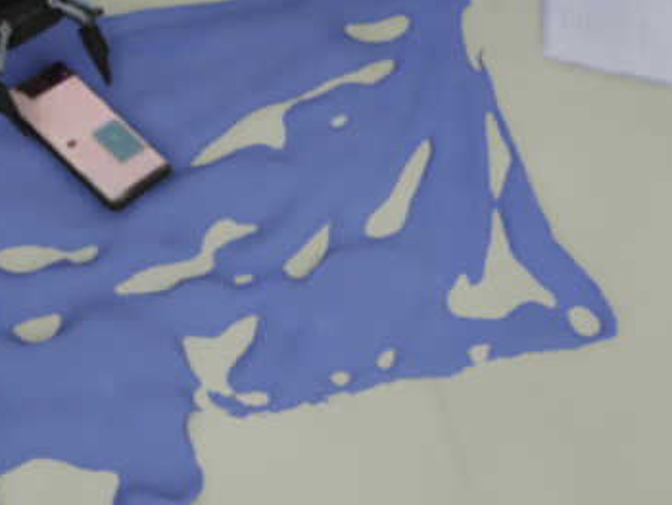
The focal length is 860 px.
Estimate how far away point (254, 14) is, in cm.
94.8
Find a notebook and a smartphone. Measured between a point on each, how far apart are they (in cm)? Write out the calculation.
Notebook: at (634, 31), depth ≈ 108.5 cm
Smartphone: at (116, 152), depth ≈ 81.5 cm
Gap in the image plane ≈ 60.9 cm
Depth gap = 108.5 - 81.5 = 27.0 cm
Distance = √(gap in the image plane² + depth gap²) = √(60.9² + 27.0²) = 66.6 cm
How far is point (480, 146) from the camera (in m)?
0.936
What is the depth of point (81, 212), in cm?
79.6
